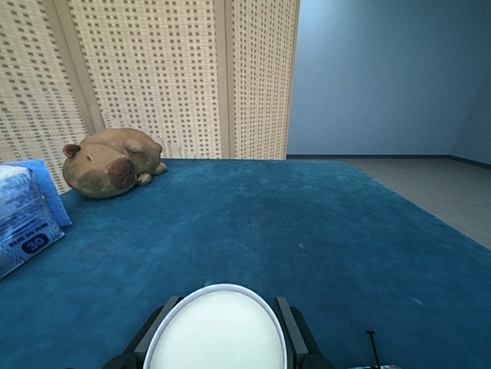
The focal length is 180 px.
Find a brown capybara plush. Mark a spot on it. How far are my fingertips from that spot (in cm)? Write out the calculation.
Where the fingertips would meet: pixel (228, 312), depth ≈ 11.1 cm
Brown capybara plush: pixel (103, 153), depth ≈ 32.1 cm
Ahead = object depth - fingertip depth = 32.1 - 11.1 = 21.0 cm
Right of the fingertips ≈ -24.0 cm
Down from the fingertips ≈ -13.3 cm
Distance = sqrt(ahead^2 + right^2 + down^2) = sqrt(21.0^2 + (-24.0)^2 + (-13.3)^2) = 34.6 cm
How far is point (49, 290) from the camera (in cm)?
17.6
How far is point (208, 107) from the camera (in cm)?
68.1
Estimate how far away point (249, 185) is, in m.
0.41
